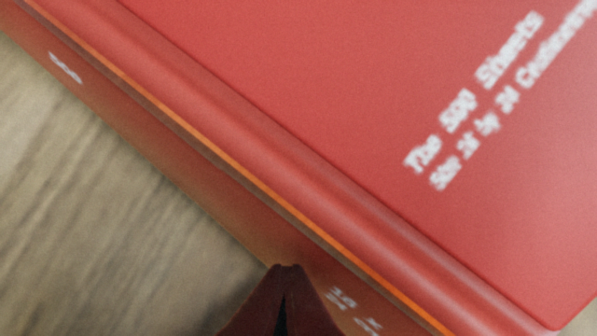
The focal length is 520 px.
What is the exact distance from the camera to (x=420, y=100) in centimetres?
8.9

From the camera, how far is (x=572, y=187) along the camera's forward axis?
84mm

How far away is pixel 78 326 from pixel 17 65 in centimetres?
7.2

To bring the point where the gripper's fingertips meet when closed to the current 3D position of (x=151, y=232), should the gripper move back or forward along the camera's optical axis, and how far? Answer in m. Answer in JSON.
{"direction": "forward", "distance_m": 0.022}

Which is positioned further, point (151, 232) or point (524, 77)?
point (151, 232)

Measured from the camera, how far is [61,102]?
13.9 centimetres

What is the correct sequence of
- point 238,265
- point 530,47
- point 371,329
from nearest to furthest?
point 530,47 → point 371,329 → point 238,265

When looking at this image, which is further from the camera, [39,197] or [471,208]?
[39,197]

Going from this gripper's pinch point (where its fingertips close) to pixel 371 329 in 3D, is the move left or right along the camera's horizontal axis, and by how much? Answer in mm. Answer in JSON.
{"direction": "right", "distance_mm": 18}

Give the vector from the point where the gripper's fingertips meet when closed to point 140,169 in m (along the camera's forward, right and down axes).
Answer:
(0.027, -0.038, -0.022)

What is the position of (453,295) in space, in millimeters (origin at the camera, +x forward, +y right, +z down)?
(89, 26, 22)

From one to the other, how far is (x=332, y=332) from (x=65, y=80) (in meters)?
0.098

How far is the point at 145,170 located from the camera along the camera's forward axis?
0.441ft

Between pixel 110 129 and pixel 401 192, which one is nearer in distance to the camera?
pixel 401 192

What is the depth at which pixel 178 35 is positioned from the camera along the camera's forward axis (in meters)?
0.100

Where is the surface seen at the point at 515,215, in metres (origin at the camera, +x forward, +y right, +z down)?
(0.087, 0.036, 0.008)

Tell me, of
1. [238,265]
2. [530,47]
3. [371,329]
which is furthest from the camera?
[238,265]

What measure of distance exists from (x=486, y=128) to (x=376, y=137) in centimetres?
1.8

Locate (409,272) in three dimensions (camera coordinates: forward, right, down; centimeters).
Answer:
(9.0, 1.9, 1.8)

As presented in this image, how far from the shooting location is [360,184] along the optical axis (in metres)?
0.094

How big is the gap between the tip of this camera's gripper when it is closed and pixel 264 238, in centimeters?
1.0

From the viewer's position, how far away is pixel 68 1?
0.337 feet

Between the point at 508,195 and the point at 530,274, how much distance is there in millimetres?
14

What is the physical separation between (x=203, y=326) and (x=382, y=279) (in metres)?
0.053

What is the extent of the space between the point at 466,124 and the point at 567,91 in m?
0.016

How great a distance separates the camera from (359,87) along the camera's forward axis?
91 millimetres

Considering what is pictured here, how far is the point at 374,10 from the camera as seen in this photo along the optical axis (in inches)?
3.50
